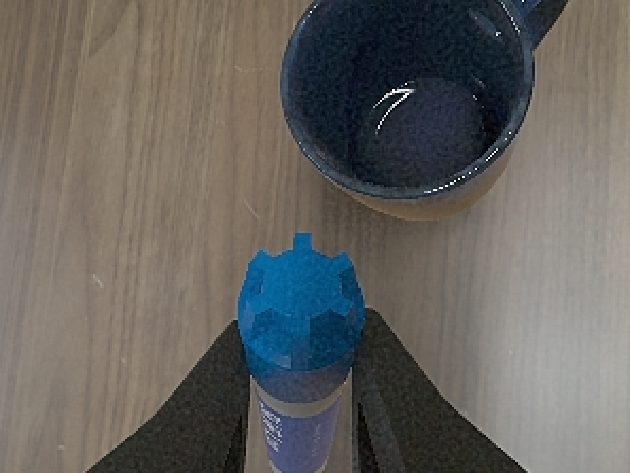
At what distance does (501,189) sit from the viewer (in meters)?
0.322

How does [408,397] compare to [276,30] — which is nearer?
[408,397]

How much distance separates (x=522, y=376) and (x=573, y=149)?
0.104 m

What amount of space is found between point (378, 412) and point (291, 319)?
1.6 cm

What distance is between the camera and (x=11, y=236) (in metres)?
0.378

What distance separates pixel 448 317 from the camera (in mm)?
321

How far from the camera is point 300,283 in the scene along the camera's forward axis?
0.303ft

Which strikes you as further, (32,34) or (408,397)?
(32,34)

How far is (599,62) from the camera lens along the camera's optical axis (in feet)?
1.045

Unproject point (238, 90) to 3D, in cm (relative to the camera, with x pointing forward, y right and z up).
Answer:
(35.8, -3.9, 7.5)

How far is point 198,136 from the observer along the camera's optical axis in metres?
0.360

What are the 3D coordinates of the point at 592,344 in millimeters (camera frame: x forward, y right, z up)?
(305, 120, -47)

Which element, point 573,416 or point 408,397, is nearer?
point 408,397

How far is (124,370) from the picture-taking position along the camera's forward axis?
354 millimetres

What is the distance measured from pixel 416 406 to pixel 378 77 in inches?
10.00

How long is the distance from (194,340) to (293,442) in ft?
0.694

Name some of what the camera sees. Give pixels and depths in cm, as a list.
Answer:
- dark blue mug (397, 73): 31.9 cm

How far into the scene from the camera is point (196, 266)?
352 mm
